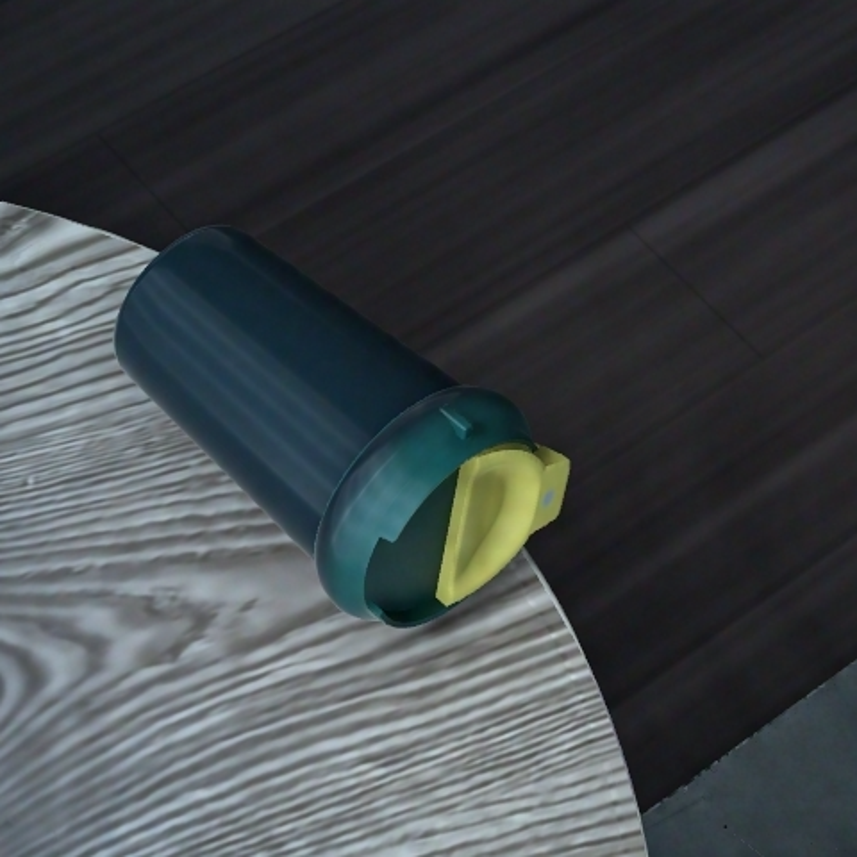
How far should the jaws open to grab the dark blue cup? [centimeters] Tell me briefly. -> To grasp the dark blue cup, the gripper must open about 7.0 cm.
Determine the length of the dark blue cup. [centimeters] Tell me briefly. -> A ruler laid along the dark blue cup would read about 15.3 cm.
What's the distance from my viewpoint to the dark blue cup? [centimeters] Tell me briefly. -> Looking through the camera, the dark blue cup is about 83.4 cm away.
